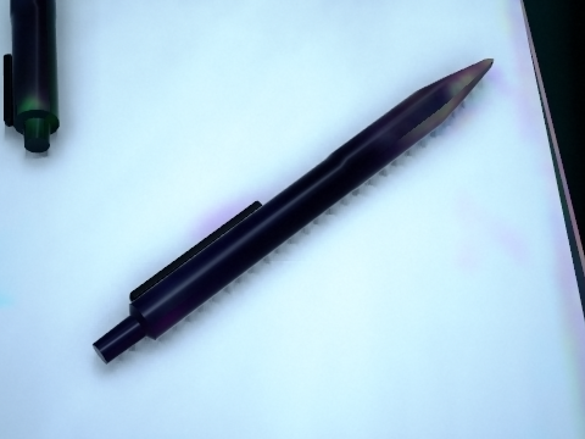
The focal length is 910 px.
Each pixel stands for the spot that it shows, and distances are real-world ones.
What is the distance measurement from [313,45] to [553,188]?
7.2 cm

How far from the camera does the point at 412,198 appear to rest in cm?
21.8

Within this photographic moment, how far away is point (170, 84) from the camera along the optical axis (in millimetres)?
234

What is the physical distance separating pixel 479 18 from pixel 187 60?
8.0 centimetres

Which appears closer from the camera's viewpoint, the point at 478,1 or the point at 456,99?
the point at 456,99

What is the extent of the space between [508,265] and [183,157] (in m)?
0.081

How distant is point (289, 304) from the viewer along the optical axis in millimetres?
202

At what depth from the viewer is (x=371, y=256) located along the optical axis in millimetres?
209

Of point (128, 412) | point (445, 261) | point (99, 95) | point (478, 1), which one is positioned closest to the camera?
point (128, 412)

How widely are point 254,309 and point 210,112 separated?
0.184 ft

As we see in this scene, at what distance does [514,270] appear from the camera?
20.9cm

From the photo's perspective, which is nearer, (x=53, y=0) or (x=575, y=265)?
(x=575, y=265)

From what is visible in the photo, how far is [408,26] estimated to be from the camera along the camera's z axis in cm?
24.8

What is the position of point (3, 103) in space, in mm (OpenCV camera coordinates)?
(-73, -30, 229)

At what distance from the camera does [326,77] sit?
238mm

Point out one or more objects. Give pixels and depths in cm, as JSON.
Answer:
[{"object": "black pen", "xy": [277, 227], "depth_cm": 20.2}]

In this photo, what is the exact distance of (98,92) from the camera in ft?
0.762

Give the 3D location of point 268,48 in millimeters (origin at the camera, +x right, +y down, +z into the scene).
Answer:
(-6, -45, 242)
